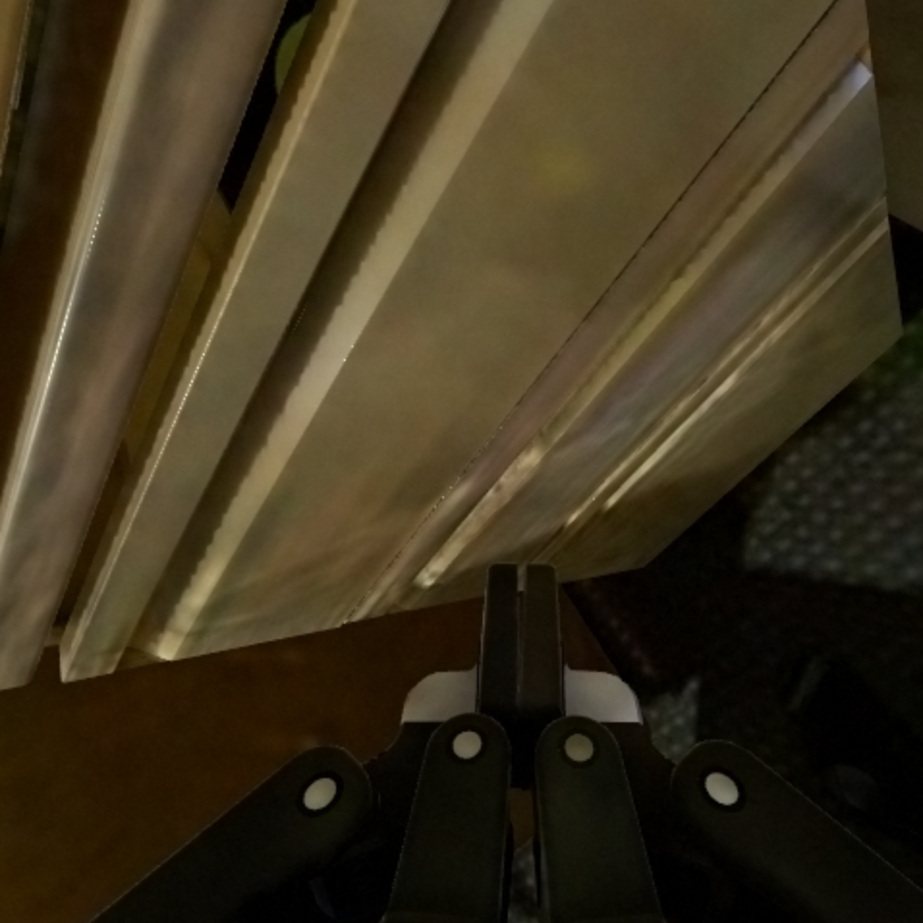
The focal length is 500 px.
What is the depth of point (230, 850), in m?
0.059
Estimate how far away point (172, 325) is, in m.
0.371
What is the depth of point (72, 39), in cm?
18.4
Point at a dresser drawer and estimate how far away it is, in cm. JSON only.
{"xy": [723, 244], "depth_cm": 23.8}
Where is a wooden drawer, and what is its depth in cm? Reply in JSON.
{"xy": [130, 22], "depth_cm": 9.8}
